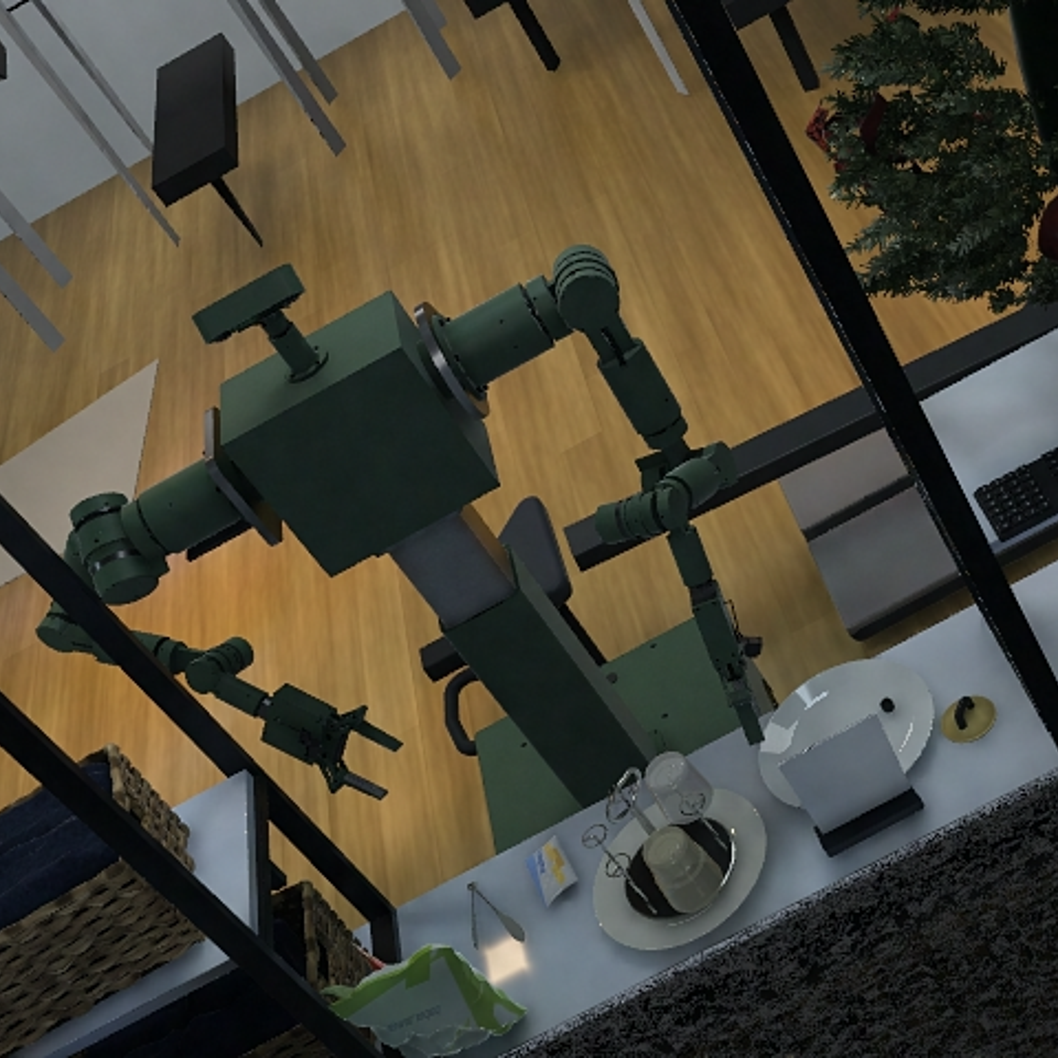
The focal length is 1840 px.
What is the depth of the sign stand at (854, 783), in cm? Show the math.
Actual size ~ 14.4 cm
Opposite edges: (806, 809), (898, 760)
Size in the image = sqrt((898 - 806)**2 + (809 - 760)**2) = 104 px
Depth = focal length * actual size / size in the image = 1840 * 14.4 / 104 = 254.8 cm
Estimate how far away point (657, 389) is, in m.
2.686
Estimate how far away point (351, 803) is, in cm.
409.4
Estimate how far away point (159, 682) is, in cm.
251.6
